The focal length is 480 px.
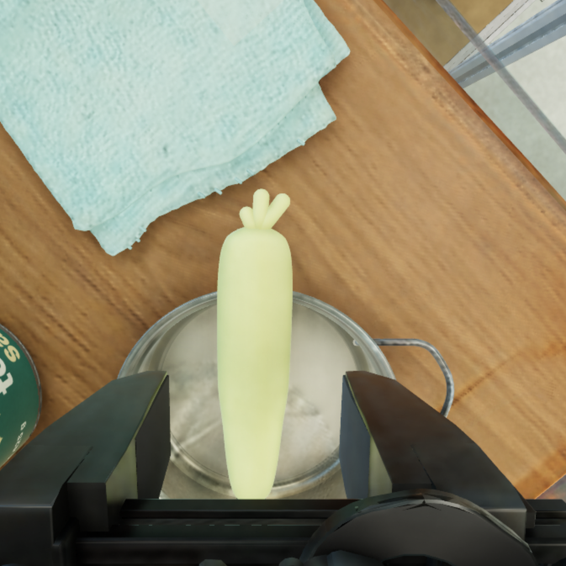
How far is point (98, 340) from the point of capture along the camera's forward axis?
0.184m

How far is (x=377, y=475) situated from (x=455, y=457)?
0.012 m

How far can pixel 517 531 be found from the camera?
0.203 ft

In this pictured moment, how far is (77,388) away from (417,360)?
136 mm

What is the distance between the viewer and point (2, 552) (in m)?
0.061

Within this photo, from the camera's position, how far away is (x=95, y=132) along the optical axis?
162mm

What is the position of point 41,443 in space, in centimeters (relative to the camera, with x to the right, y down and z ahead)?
(-3.9, 2.6, 7.5)

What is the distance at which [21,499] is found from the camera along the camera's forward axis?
0.061 m

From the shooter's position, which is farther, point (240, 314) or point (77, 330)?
point (77, 330)

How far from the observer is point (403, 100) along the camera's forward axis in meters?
0.170

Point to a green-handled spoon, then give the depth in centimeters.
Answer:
(241, 360), 13.7 centimeters

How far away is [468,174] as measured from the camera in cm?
17.5

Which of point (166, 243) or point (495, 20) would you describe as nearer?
point (166, 243)

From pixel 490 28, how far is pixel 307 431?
677 millimetres

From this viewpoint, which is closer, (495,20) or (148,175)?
(148,175)

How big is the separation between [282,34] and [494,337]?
0.136 metres

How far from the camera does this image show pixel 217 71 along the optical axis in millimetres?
159

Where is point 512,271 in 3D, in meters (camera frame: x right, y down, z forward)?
(0.087, -0.004, 0.183)
